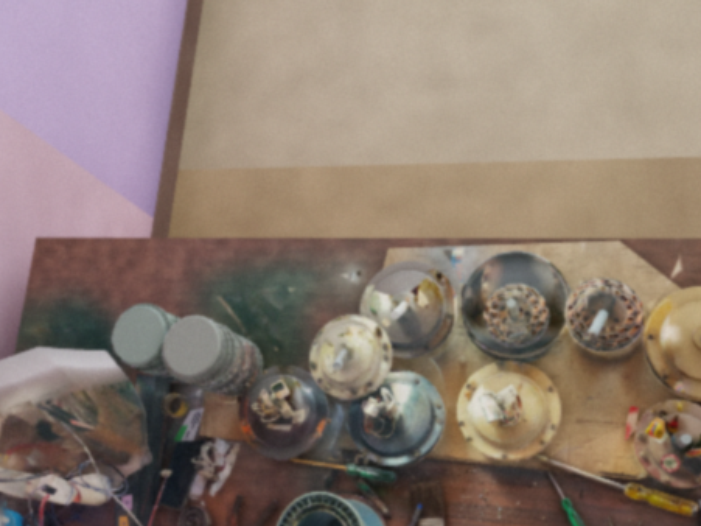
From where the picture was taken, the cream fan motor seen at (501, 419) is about 5.1 ft away.
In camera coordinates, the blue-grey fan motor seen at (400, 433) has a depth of 5.3 ft.
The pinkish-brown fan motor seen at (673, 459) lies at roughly 4.9 ft from the camera.
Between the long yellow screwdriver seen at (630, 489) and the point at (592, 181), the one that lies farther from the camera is the point at (592, 181).
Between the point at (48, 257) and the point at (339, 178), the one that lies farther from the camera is the point at (339, 178).
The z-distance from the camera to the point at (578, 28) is 8.7 ft.
